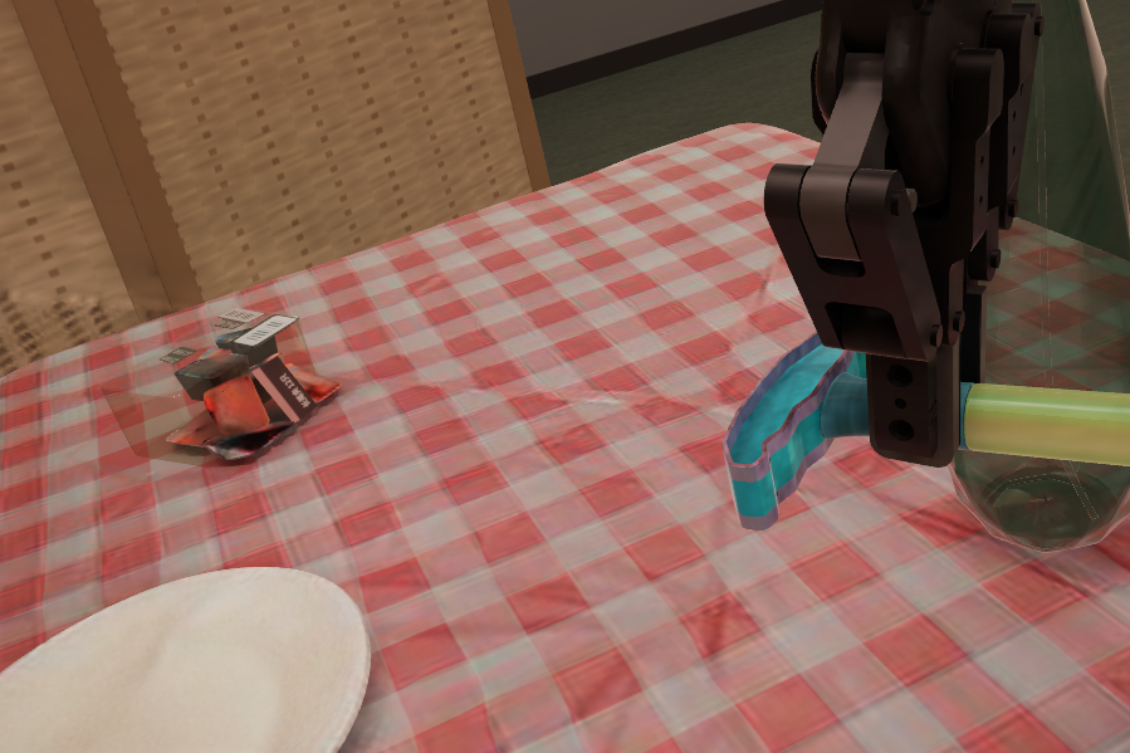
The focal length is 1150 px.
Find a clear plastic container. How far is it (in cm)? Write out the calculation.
Location: (205, 426)
Edge pixels: (129, 445), (324, 377)
Size in pixels = sqrt((324 - 129)^2 + (445 - 377)^2) = 207 px
Actual size ≈ 12.9 cm
Distance = focal length * actual size / size in pixels = 1150 * 12.9 / 207 = 71.7 cm
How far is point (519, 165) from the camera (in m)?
1.452
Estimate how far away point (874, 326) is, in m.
0.253
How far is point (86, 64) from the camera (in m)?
1.016
